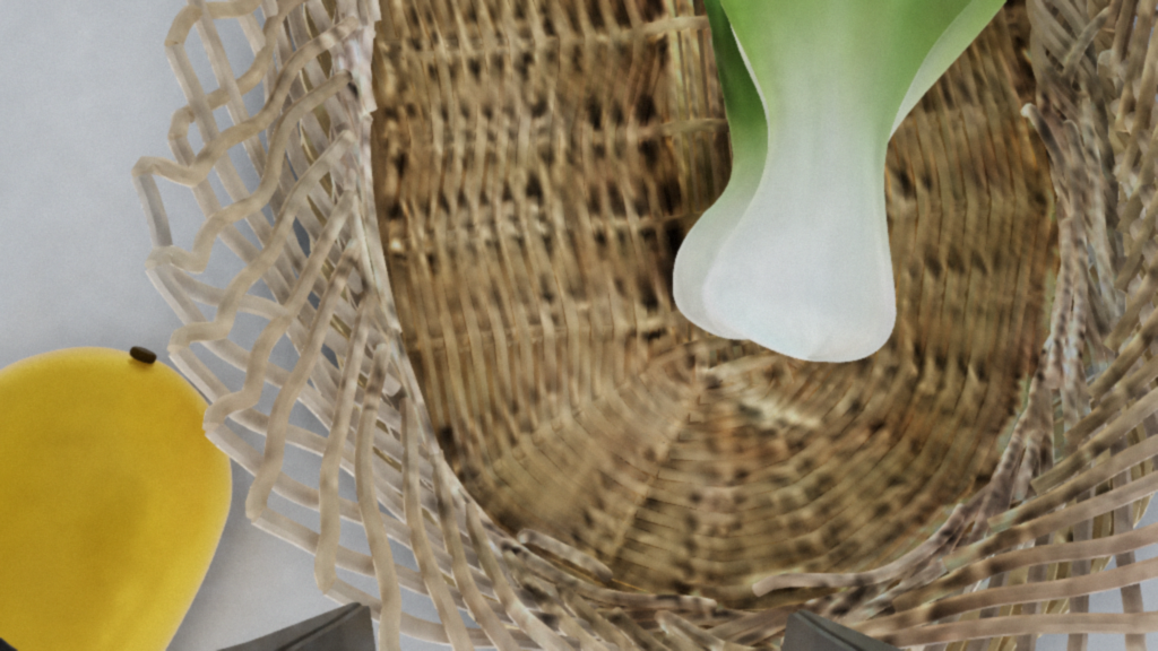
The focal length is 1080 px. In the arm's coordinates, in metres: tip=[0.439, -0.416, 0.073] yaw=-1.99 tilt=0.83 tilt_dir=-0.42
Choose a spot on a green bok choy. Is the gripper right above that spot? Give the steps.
Green bok choy: pixel (805, 101)
Where the gripper would land: (575, 609)
Gap right in the image ≈ 0.047 m
Gap up in the image ≈ 0.106 m
Image right, in the arm's axes = (cos(yaw), sin(yaw)) = (cos(-1.99), sin(-1.99)) = (-0.407, -0.913)
Image up, in the arm's axes = (-sin(yaw), cos(yaw)) = (0.913, -0.407)
Move = gap right * image right + gap up * image up = 0.047 * (-0.407, -0.913) + 0.106 * (0.913, -0.407) = (0.078, -0.086) m
New position = tip + move = (0.439, -0.416) + (0.078, -0.086) = (0.517, -0.502) m
Distance to move = sqrt(0.078^2 + (-0.086)^2) = 0.116 m
Lined up (within 0.02 m)? 0.116 >= 0.02, so no
